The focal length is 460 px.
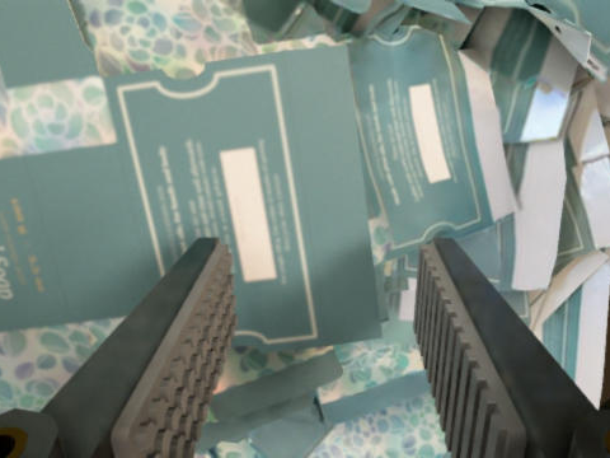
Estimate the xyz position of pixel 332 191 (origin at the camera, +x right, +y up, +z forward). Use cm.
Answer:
(0.7, 1.0, 12.2)

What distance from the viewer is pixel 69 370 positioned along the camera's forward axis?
0.464ft

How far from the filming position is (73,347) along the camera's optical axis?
0.457ft

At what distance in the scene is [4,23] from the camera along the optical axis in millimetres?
119

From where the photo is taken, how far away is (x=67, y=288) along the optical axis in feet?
0.442

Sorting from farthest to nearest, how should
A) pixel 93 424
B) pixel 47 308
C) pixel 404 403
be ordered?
pixel 404 403, pixel 47 308, pixel 93 424

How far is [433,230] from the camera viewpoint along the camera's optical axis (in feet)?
0.540

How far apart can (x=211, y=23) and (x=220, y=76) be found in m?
0.043

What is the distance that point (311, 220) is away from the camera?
12.5cm

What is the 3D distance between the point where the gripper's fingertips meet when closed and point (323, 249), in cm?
2.3

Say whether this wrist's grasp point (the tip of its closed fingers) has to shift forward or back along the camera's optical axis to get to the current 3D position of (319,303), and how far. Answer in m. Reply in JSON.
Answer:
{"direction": "forward", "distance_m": 0.025}

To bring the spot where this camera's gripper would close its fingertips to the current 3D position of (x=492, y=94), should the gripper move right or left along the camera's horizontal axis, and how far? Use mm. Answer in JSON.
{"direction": "right", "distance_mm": 66}

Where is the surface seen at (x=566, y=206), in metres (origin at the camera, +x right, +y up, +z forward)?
(0.101, 0.009, 0.174)

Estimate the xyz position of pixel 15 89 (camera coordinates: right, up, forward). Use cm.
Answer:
(-7.3, 3.5, 12.2)

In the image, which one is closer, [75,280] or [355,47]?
[75,280]

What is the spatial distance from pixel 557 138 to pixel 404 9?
76mm

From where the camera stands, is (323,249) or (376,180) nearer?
(323,249)

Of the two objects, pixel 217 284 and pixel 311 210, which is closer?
pixel 217 284

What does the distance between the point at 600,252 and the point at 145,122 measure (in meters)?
0.184

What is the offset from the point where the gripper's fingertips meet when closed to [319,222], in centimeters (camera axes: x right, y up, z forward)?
(-0.1, 1.5, 2.0)

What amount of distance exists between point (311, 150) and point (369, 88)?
5.2 cm

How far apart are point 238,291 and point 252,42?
8.1 cm

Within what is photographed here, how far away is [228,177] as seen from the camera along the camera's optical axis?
124 mm

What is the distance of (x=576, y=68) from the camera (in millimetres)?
164

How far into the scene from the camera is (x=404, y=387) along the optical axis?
0.181m

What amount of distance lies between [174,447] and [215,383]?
0.070 feet

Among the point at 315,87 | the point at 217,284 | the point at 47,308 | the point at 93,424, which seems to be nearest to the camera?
the point at 93,424
